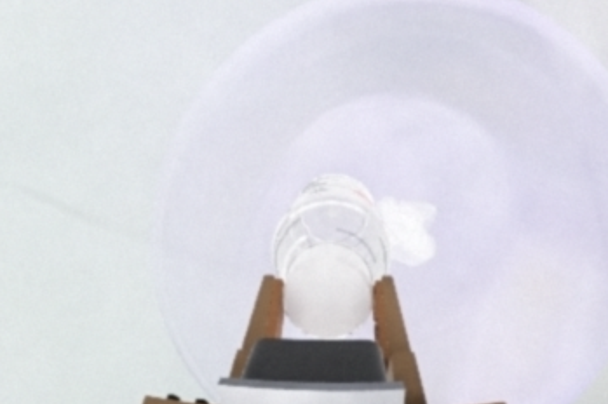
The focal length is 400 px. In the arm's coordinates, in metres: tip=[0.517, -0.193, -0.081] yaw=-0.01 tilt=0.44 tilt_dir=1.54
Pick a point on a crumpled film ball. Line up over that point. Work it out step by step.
Crumpled film ball: pixel (412, 244)
Going straight down, the gripper lands at: (328, 282)
Error right in the image ≈ 0.059 m
Error up in the image ≈ -0.026 m (measured parallel to the ground, though from here the point appears above the landing spot)
Image right, in the arm's axes = (cos(yaw), sin(yaw)) = (cos(-0.01), sin(-0.01)) = (1.000, -0.010)
Image up, in the arm's axes = (-sin(yaw), cos(yaw)) = (0.010, 1.000)
Move = error right · image right + error up · image up = 0.059 · (1.000, -0.010) + (-0.026) · (0.010, 1.000) = (0.059, -0.027) m
Target = tip + move = (0.517, -0.193) + (0.059, -0.027) = (0.576, -0.220) m
Distance to move = √(0.059² + (-0.027)²) = 0.065 m
Lined up to begin with (within 0.02 m)? 0.065 ≥ 0.02, so no
